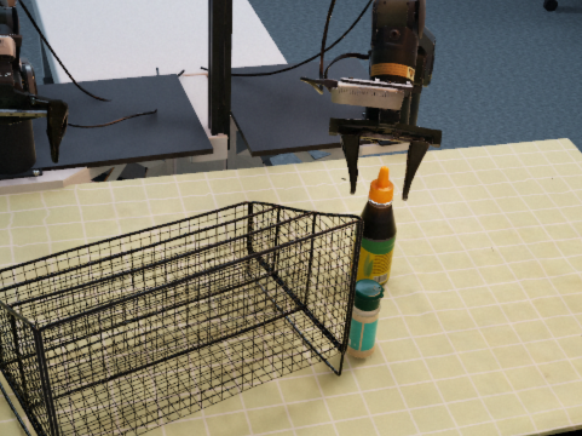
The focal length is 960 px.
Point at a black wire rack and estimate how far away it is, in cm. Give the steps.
Position in the image: (33, 420)
Endpoints: (0, 389), (355, 284)
Size in the image = √((355 − 0)² + (389 − 284)²) = 370 px
True size ≈ 40.3 cm
Depth = focal length × true size ÷ size in the image = 960 × 40.3 ÷ 370 = 104.6 cm
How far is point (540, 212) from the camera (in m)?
1.48
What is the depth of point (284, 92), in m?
1.62
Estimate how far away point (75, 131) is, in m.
1.46
